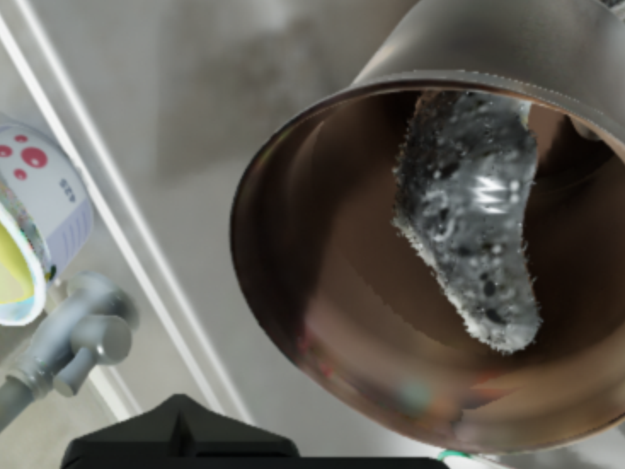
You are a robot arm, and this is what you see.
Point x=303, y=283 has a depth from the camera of 0.291 m.
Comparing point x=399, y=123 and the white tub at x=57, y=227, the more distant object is point x=399, y=123.
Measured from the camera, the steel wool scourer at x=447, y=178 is 0.280 m away.
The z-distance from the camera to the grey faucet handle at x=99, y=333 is 0.332 m.
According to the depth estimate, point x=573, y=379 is 0.258 m from the camera.
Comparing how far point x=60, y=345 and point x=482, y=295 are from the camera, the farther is point x=60, y=345.
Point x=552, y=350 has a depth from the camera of 0.273 m.
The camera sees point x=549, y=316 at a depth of 0.292 m.
